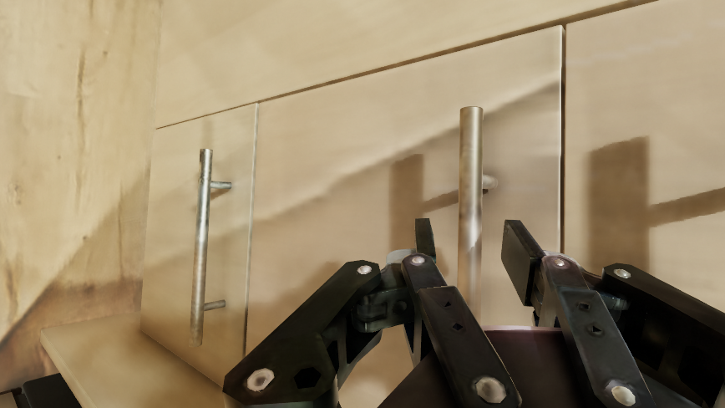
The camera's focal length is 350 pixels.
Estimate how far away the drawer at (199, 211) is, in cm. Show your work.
Actual span ≈ 30.2 cm
Opposite edges: (191, 365), (204, 116)
Span in pixels = √((204 − 191)² + (365 − 116)²) = 249 px
Distance = focal length × actual span / span in pixels = 350 × 30.2 / 249 = 42.4 cm
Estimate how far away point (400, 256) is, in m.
0.136
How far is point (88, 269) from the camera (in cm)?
56.4
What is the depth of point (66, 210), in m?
0.543
